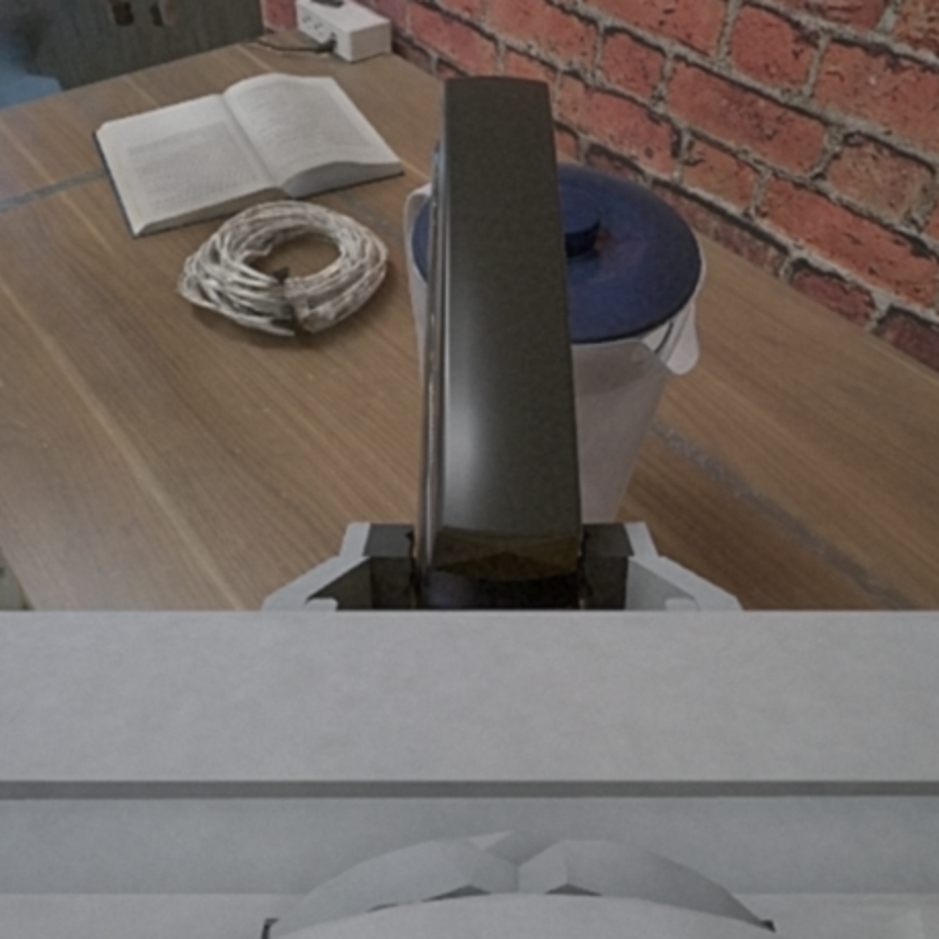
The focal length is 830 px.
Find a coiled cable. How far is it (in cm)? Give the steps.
Position in the image: (224, 248)
Edges: (212, 237), (367, 299)
Span in pixels = √((367 - 212)² + (299 - 237)²) = 167 px
Real span ≈ 15.9 cm
Depth = focal length × real span / span in pixels = 830 × 15.9 / 167 = 79.0 cm
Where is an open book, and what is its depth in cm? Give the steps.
Position in the image: (273, 146)
Edges: (108, 178), (363, 118)
Span in pixels = √((363 - 108)² + (178 - 118)²) = 262 px
Real span ≈ 30.8 cm
Depth = focal length × real span / span in pixels = 830 × 30.8 / 262 = 97.6 cm
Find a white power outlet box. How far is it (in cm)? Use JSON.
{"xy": [328, 13], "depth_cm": 117.9}
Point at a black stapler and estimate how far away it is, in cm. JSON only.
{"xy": [471, 557], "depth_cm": 16.9}
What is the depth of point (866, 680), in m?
0.121
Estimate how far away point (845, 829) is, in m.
0.100
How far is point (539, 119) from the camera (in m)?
0.224
